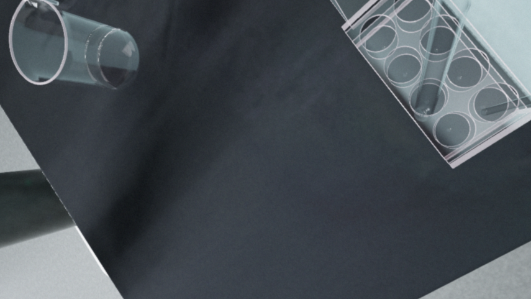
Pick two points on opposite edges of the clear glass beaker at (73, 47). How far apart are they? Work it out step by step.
Actual size ≈ 8.8 cm
Edges: (61, 84), (85, 15)
Size in pixels = √((85 - 61)² + (84 - 15)²) = 73 px
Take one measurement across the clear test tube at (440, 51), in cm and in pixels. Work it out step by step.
Actual size ≈ 1.9 cm
Edges: (426, 47), (453, 56)
Size in pixels = √((453 - 426)² + (56 - 47)²) = 28 px
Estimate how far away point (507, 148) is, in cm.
33.4
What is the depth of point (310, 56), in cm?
39.4
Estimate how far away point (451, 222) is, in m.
0.36
